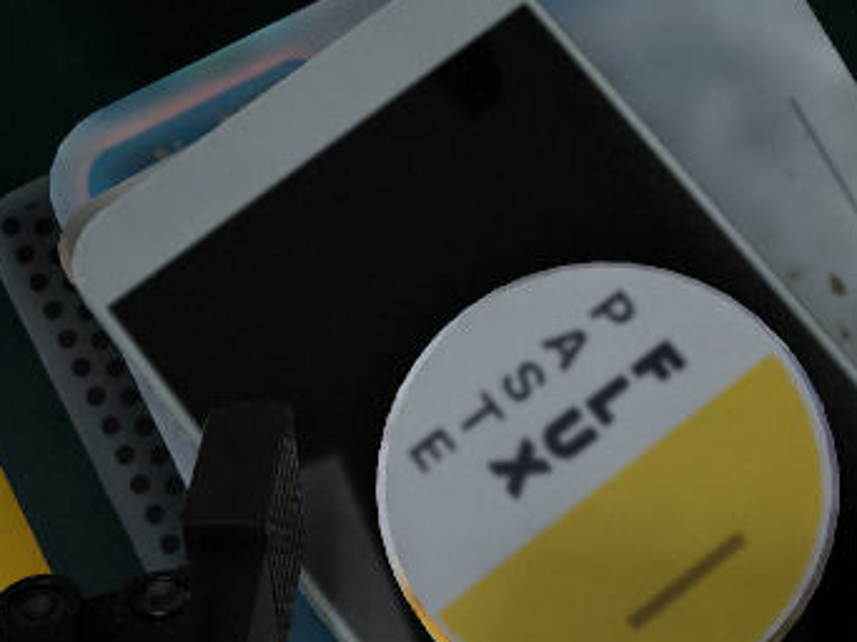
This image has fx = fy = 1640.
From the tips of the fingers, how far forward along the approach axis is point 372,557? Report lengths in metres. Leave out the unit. 0.014
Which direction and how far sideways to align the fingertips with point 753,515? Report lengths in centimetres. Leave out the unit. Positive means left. -1.6
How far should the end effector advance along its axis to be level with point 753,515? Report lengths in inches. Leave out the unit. 0.2
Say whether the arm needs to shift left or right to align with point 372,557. left
